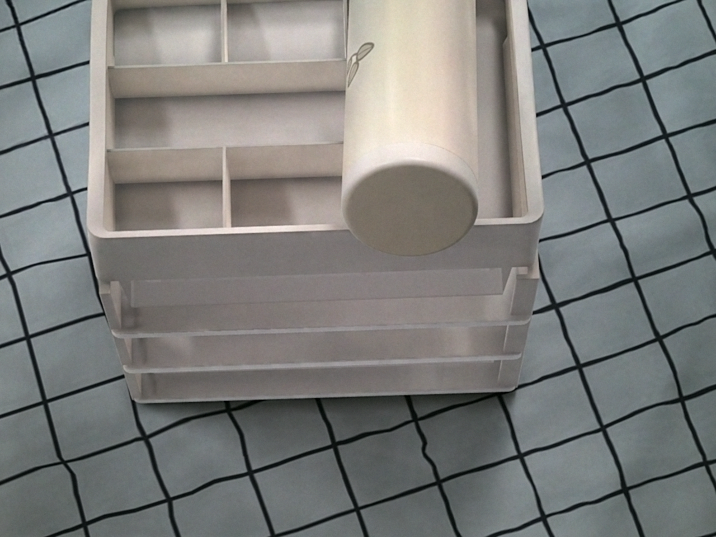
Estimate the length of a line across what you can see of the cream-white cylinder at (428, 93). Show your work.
Actual size: about 6.1 cm
Edges: (345, 93), (476, 93)
Size in pixels = 476 - 345 = 131 px
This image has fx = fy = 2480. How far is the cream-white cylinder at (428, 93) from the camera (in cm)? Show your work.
Distance from the camera = focal length * actual size / size in pixels = 2480 * 6.1 / 131 = 115.5 cm
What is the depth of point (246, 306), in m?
1.263
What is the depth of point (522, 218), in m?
1.154
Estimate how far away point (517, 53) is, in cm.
120.0
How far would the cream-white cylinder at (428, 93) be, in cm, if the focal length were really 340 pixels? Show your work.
Distance from the camera = focal length * actual size / size in pixels = 340 * 6.1 / 131 = 15.8 cm
